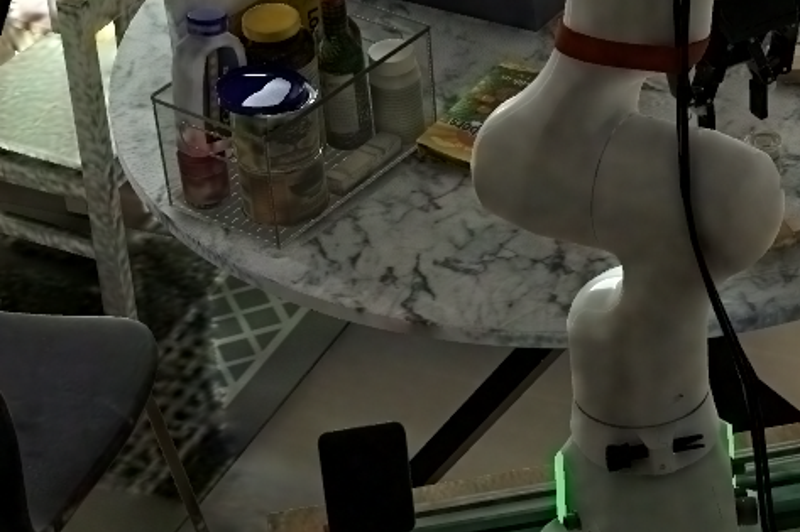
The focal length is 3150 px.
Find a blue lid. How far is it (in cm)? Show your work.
Pixel: (276, 93)
Edges: (214, 92), (305, 85)
Size in pixels = √((305 − 214)² + (92 − 85)²) = 91 px
True size ≈ 8.7 cm
Distance from the camera = focal length × true size ÷ size in pixels = 3150 × 8.7 ÷ 91 = 301.2 cm
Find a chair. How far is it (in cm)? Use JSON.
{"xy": [102, 365], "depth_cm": 334.1}
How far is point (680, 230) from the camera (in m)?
2.36
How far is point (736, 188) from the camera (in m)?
2.35
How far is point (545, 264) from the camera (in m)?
2.96
